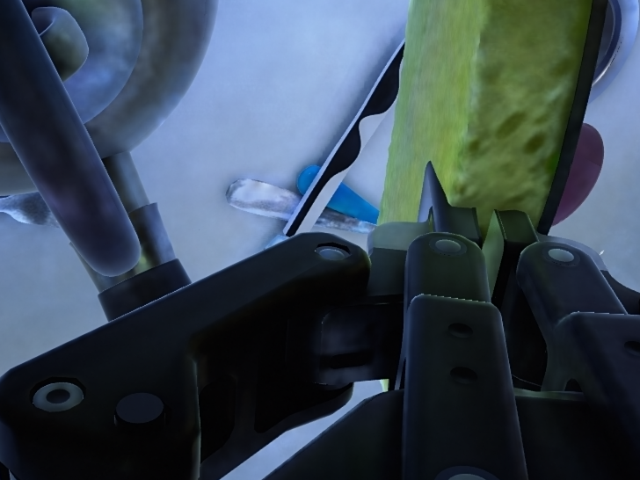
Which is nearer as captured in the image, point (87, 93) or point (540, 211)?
point (540, 211)

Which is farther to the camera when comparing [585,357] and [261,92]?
[261,92]

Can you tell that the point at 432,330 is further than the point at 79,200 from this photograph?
No

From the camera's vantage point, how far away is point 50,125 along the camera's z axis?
17.6cm

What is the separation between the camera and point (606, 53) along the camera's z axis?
0.59 metres

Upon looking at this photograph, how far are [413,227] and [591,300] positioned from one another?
38mm

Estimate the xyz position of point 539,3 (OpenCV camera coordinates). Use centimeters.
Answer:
(3.5, -3.8, 12.9)

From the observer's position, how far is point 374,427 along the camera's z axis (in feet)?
0.30

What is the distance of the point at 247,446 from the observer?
116mm

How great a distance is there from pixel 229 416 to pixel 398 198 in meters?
0.10

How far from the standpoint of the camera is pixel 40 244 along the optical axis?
463 millimetres

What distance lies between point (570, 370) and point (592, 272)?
25 millimetres

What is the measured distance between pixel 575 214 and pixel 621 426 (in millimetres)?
611

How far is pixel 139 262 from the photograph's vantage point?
0.32 metres

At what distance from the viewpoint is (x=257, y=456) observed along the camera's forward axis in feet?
1.70

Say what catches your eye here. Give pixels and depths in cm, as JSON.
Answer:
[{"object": "fork", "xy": [265, 197], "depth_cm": 51.1}, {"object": "pastry brush", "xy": [304, 211], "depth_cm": 51.8}]

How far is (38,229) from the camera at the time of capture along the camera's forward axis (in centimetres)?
45.7

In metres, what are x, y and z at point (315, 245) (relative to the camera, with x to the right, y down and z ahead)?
(-0.001, 0.001, 0.122)
